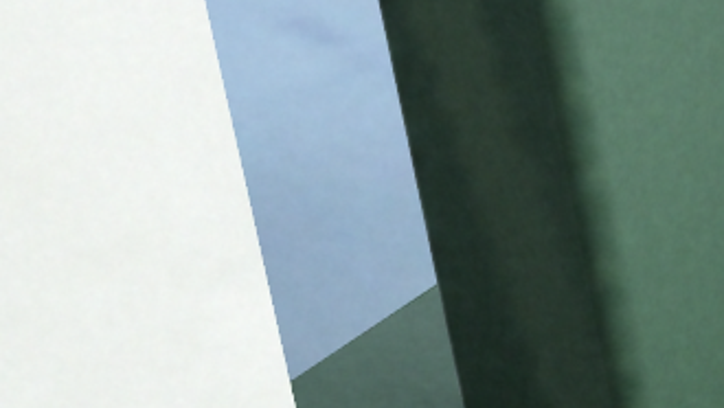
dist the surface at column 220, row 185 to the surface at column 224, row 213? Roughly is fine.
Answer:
1 cm
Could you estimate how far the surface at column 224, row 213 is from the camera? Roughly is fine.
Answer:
239 cm
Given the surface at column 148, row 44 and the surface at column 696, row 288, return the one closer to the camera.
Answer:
the surface at column 148, row 44
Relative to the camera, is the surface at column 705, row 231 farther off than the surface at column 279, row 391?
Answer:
yes
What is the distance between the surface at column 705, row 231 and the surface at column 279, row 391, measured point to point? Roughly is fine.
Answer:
97 cm
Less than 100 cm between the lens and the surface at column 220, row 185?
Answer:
no
